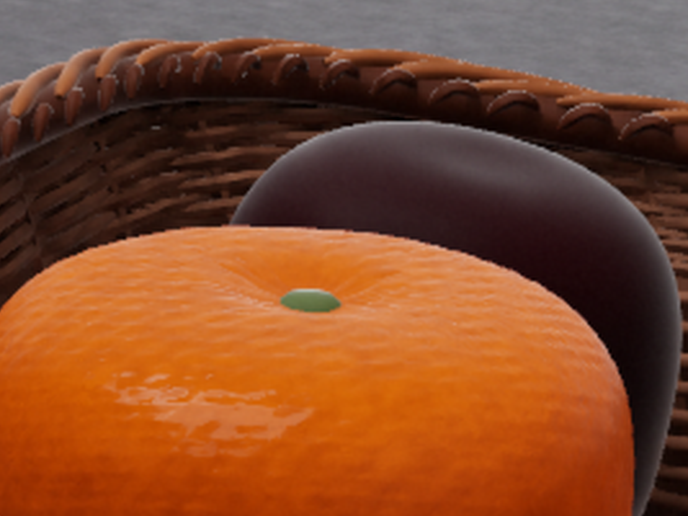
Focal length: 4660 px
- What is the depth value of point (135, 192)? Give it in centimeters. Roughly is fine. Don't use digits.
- sixty-one centimetres
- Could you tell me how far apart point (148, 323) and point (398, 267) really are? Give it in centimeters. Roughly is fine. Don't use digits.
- four centimetres
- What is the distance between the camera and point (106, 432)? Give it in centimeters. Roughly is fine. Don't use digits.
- forty-nine centimetres
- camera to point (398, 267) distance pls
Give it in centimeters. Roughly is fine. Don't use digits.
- fifty-two centimetres
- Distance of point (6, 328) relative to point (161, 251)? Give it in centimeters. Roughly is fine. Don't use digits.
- two centimetres
